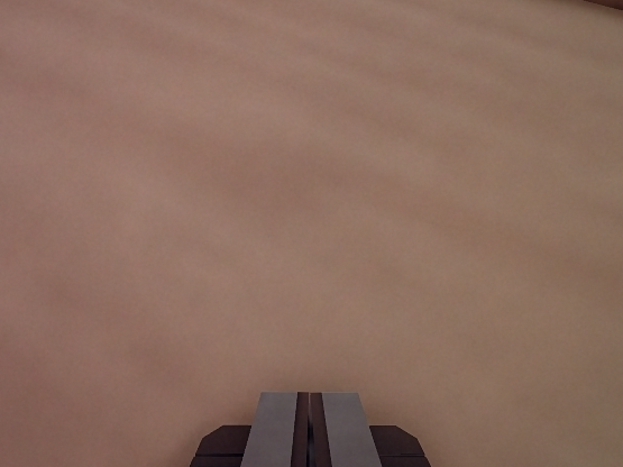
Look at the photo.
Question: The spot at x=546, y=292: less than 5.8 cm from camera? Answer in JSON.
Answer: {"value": false}

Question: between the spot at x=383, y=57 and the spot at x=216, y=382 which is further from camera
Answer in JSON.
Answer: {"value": "spot at x=383, y=57"}

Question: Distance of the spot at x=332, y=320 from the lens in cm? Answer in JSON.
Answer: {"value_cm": 12.5}

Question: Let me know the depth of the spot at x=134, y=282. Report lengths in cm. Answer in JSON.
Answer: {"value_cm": 13.6}

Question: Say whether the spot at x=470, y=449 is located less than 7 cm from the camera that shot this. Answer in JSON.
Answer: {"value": false}

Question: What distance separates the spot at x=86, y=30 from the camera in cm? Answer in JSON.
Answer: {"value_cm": 19.5}

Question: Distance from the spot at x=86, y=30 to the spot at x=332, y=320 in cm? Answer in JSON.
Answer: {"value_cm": 12.1}

